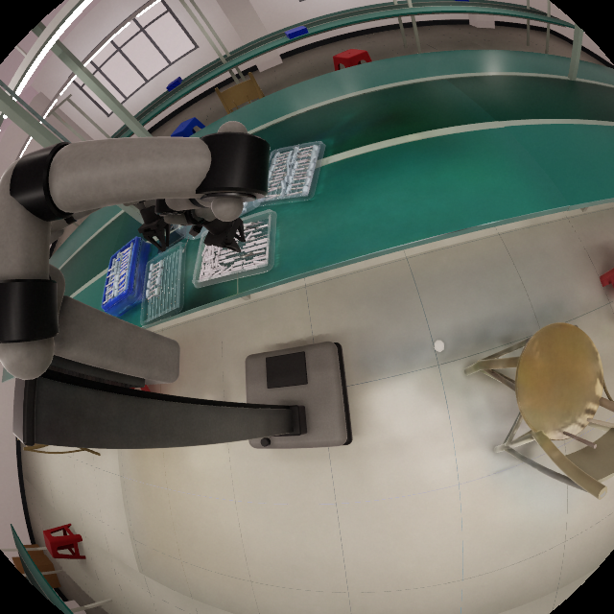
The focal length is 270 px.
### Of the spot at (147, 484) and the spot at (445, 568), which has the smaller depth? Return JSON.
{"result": "spot at (445, 568)"}

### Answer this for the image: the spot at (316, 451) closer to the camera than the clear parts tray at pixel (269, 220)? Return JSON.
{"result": false}

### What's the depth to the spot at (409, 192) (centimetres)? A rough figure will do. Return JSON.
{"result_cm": 68}

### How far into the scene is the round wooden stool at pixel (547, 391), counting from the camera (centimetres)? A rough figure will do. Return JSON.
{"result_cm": 58}

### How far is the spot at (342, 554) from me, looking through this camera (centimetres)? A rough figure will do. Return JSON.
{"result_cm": 95}

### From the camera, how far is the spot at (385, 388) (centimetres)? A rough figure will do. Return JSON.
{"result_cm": 121}

